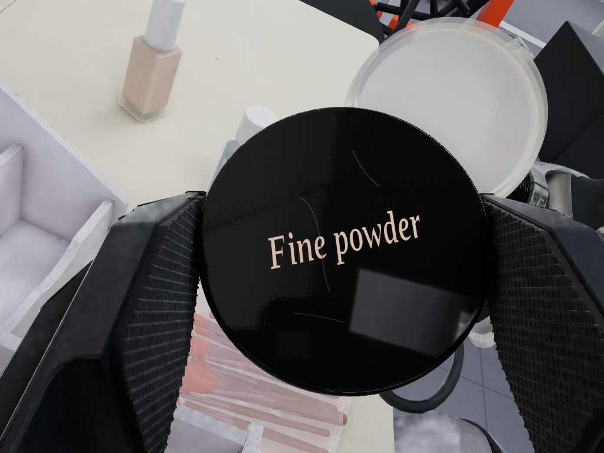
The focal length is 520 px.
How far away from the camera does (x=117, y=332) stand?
5.8cm

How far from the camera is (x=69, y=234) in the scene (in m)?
0.32

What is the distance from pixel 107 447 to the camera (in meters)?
0.06

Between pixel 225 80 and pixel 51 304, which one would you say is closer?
pixel 51 304

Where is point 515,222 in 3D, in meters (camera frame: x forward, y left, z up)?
(0.083, -0.034, 0.001)

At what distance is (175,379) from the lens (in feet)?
0.27

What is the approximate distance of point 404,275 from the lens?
0.292ft

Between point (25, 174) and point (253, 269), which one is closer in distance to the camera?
point (253, 269)

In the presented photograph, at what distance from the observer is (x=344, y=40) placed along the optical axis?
2.364ft

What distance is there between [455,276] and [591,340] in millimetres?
30

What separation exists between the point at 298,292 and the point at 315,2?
1.62m

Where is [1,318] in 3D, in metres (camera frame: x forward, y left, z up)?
(0.282, 0.163, -0.050)

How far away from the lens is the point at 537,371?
7.5cm

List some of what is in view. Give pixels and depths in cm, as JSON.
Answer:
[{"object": "bottle", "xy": [145, 91], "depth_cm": 41.9}]

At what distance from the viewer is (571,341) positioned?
66 mm

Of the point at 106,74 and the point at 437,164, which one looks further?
the point at 106,74

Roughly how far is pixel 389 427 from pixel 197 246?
0.982ft

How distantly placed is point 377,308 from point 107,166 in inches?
13.81
